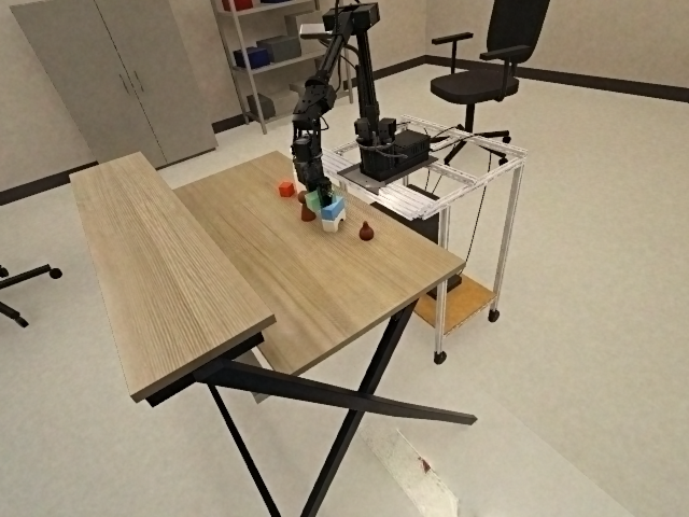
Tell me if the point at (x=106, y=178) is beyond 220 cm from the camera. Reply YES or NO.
NO.

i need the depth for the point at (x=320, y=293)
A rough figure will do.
It's 70 cm away.

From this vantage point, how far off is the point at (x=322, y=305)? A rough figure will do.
Somewhere near 67 cm.

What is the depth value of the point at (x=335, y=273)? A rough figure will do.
Estimated at 74 cm.

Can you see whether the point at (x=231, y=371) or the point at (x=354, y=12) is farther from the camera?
The point at (x=354, y=12), I'd say.

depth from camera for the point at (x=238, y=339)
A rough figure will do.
I'd estimate 47 cm.

